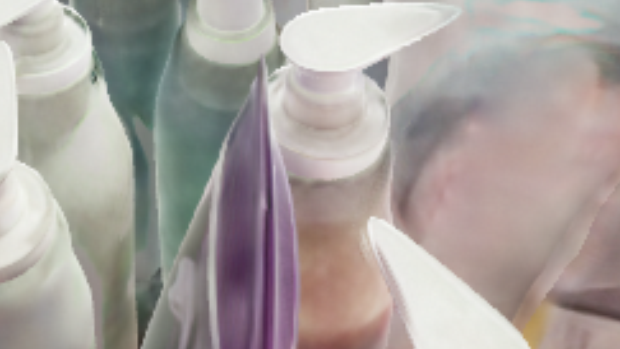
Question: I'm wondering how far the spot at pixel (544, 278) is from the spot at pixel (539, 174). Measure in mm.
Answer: 37

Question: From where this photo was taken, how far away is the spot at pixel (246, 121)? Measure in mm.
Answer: 195

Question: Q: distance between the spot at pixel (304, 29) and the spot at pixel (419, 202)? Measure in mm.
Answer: 75

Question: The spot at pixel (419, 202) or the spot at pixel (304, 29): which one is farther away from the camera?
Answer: spot at pixel (419, 202)

